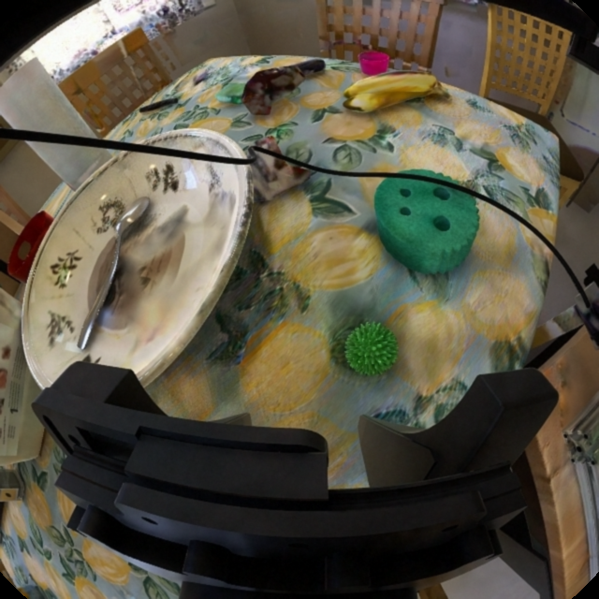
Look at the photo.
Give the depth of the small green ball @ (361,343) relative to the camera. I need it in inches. 7.3 in
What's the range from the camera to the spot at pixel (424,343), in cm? 20.6 cm
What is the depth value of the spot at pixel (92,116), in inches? 23.1 in
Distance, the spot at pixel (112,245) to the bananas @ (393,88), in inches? 17.2 in
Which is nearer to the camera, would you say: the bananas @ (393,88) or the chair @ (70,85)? the bananas
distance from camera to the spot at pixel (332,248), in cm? 25.3 cm
